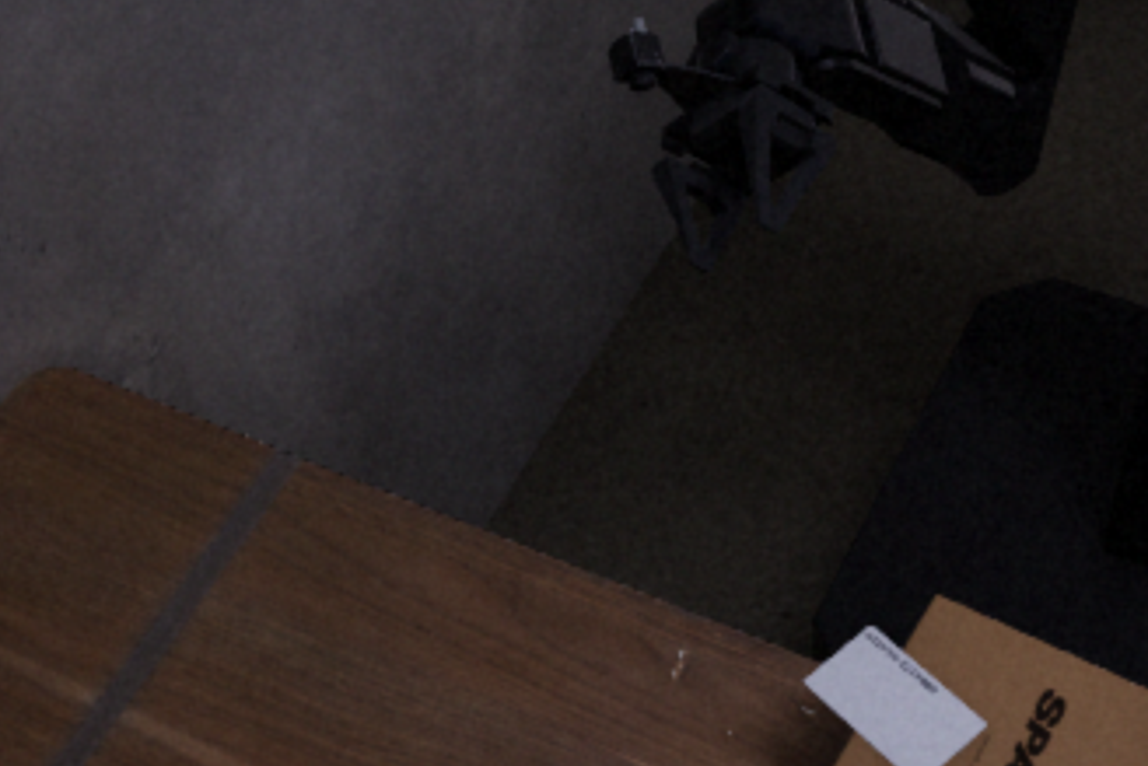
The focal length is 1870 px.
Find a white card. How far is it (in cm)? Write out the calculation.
Location: (880, 680)
Edge pixels: (836, 651), (952, 755)
Size in pixels = √((952 − 836)² + (755 − 651)²) = 156 px
Real size ≈ 8.6 cm
Depth = focal length × real size / size in pixels = 1870 × 8.6 / 156 = 103.1 cm
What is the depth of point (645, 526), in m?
2.283
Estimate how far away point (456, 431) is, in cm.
214.2
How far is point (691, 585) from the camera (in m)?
2.219
